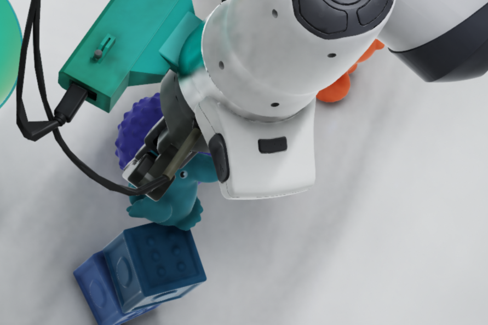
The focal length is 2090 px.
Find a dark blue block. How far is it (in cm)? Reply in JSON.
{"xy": [162, 274], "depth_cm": 157.4}
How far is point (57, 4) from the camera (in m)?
1.738
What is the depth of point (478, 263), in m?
1.808
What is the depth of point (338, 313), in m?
1.741
